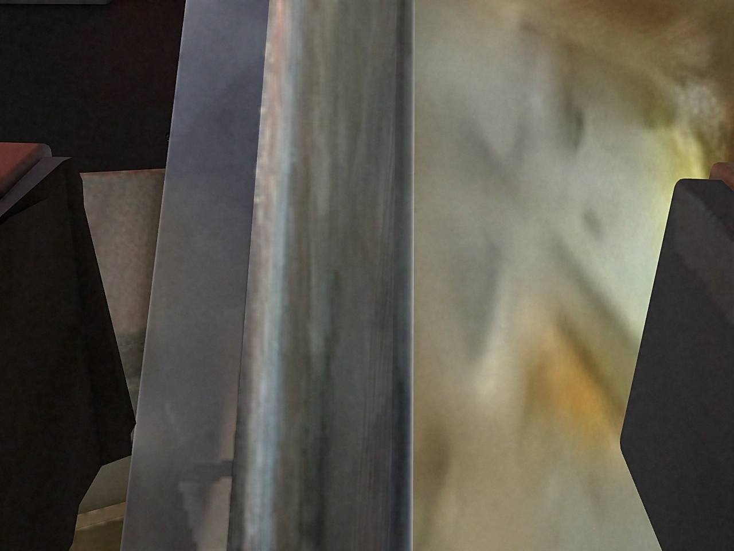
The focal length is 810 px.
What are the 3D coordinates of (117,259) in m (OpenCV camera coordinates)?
(-0.062, -0.004, 0.203)

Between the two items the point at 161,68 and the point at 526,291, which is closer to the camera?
the point at 526,291

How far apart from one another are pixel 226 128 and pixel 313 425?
0.299ft

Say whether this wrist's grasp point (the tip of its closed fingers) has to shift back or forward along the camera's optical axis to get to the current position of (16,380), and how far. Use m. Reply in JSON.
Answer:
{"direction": "back", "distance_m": 0.016}

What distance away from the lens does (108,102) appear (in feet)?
2.312

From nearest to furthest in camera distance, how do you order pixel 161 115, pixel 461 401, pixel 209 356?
pixel 209 356 → pixel 461 401 → pixel 161 115

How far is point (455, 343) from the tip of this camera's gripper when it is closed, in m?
0.180

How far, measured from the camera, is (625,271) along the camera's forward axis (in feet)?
0.947

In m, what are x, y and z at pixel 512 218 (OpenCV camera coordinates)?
(0.048, -0.019, 0.269)

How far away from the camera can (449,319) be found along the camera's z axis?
24.4 cm

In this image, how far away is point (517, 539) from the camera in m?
0.233

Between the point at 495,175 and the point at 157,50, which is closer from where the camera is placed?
the point at 495,175

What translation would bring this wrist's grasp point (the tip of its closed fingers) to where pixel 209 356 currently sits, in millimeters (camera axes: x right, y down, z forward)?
(-24, 9, 52)

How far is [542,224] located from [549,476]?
0.084 meters

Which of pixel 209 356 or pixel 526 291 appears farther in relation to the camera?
pixel 526 291

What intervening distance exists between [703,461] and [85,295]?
0.046 meters

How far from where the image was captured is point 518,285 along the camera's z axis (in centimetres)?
26.2

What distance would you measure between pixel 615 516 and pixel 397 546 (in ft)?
0.731

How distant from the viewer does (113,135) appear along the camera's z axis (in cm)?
69.6

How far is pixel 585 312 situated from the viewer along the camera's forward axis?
0.896ft

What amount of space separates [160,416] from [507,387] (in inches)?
5.07

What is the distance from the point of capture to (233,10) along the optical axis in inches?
5.72

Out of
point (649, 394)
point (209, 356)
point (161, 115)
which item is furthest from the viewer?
point (161, 115)

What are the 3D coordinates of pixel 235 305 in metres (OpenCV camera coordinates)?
(-0.017, 0.004, 0.108)

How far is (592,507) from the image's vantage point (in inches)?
9.85

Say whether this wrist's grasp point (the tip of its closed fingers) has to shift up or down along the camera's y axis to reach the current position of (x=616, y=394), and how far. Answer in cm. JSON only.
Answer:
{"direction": "down", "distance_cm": 3.6}
